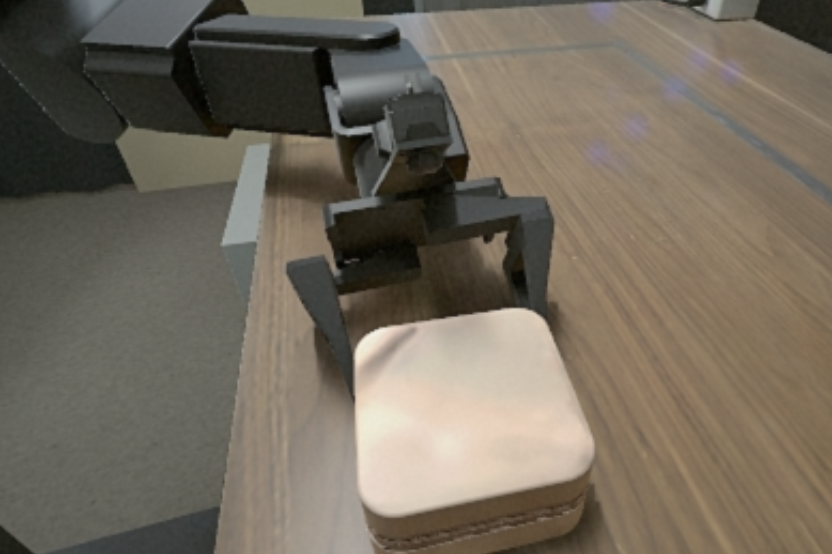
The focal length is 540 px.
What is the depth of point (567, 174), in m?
0.49
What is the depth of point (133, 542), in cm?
82.2
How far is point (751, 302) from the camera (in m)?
0.36
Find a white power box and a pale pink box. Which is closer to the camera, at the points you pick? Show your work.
White power box: pixel (734, 7), depth ≈ 85.8 cm
Pale pink box: pixel (452, 420), depth ≈ 22.9 cm
Compare the depths: 22.9 < 85.8
Closer: pale pink box
